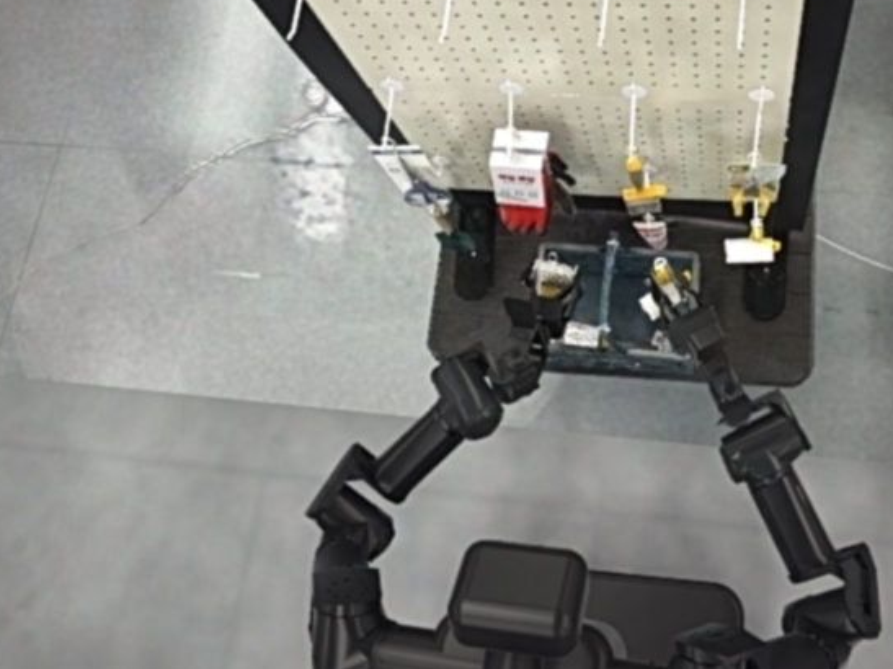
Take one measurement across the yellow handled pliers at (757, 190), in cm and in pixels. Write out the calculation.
True size ≈ 7.1 cm
Endpoints: (728, 190), (777, 190)
Size in the image = 777 - 728 = 49 px
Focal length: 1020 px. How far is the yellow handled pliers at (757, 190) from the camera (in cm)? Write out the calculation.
Depth = focal length * true size / size in the image = 1020 * 7.1 / 49 = 147.8 cm
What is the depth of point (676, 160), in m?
1.623
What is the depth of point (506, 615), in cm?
111.5
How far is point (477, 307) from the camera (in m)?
2.043
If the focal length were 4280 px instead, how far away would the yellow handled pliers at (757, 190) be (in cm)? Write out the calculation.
Depth = focal length * true size / size in the image = 4280 * 7.1 / 49 = 620.2 cm
